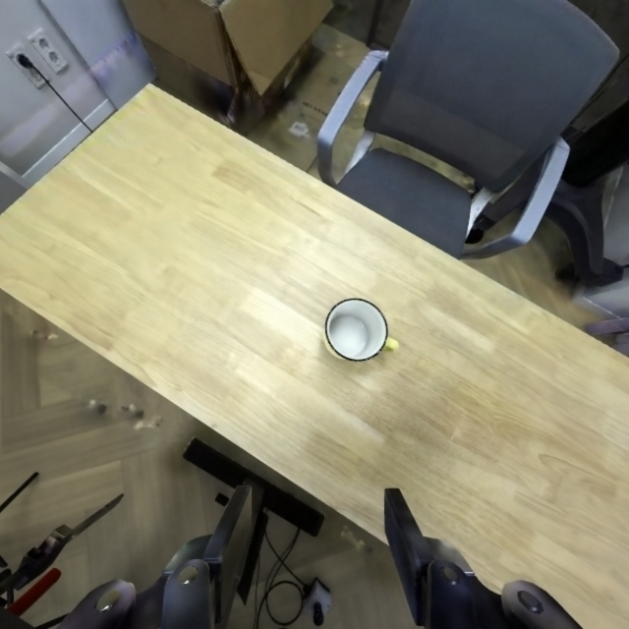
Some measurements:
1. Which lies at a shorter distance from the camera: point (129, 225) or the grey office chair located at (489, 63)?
point (129, 225)
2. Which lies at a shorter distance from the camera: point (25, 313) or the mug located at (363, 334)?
the mug located at (363, 334)
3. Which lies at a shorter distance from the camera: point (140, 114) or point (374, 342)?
point (374, 342)
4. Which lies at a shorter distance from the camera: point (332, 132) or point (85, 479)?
point (332, 132)
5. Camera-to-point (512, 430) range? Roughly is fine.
~43 centimeters
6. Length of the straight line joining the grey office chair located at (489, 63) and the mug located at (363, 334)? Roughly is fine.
~73 centimeters
